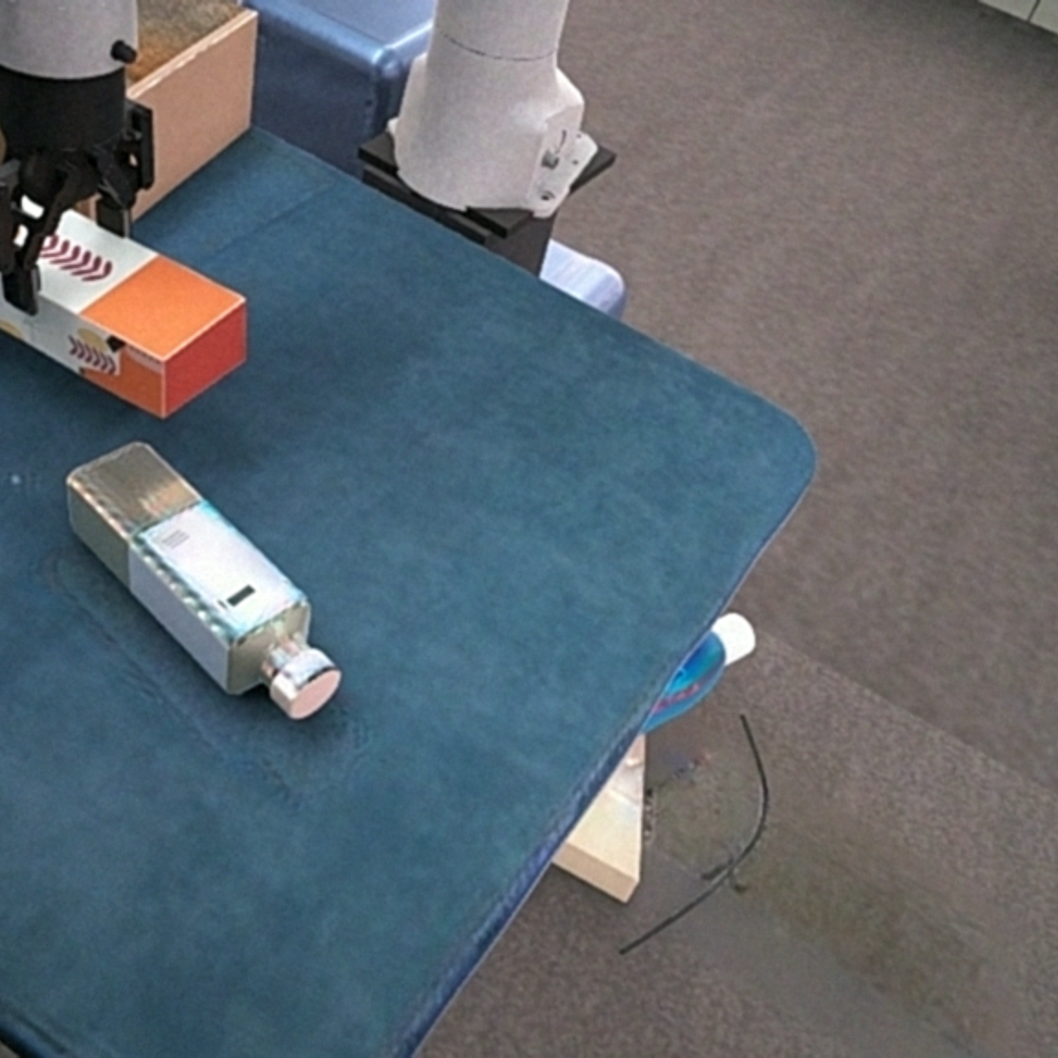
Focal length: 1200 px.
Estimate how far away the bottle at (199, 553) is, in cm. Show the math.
Actual span: about 7.2 cm
Endpoints: (144, 606), (231, 523)
Apparent span = sqrt((231 - 144)^2 + (606 - 523)^2) = 120 px
Distance from the camera = focal length * actual span / apparent span = 1200 * 7.2 / 120 = 72.0 cm
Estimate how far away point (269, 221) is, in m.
1.029
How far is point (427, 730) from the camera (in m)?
0.717
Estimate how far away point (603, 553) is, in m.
0.844
